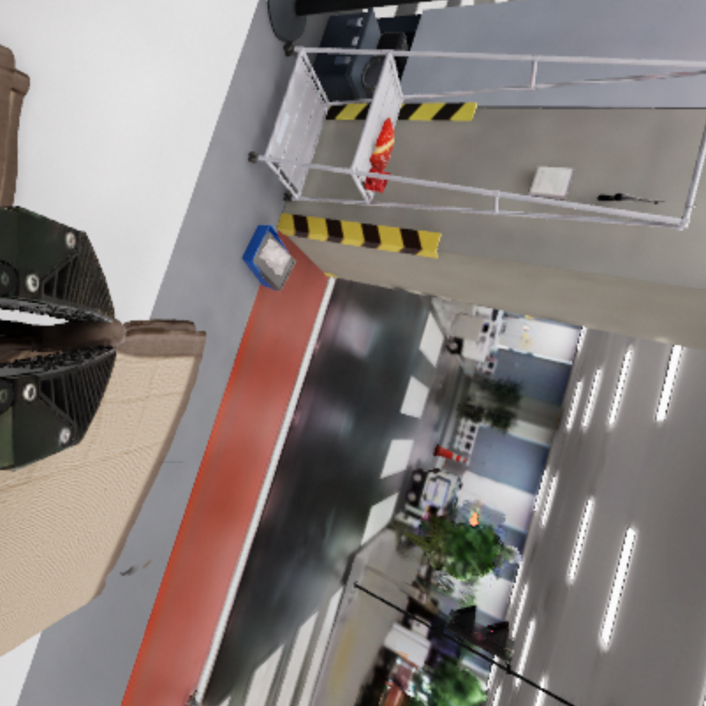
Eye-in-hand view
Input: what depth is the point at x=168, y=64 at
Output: Approx. 45.1 centimeters
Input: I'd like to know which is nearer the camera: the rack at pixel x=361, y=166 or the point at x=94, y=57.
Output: The point at x=94, y=57
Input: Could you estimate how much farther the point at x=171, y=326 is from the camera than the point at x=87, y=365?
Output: Approx. 10.1 centimeters
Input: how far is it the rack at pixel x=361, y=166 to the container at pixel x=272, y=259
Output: Approx. 58.5 centimeters
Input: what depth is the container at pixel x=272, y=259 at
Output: Approx. 209.2 centimeters
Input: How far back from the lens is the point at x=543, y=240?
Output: Approx. 193.3 centimeters
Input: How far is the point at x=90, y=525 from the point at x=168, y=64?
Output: Approx. 47.8 centimeters
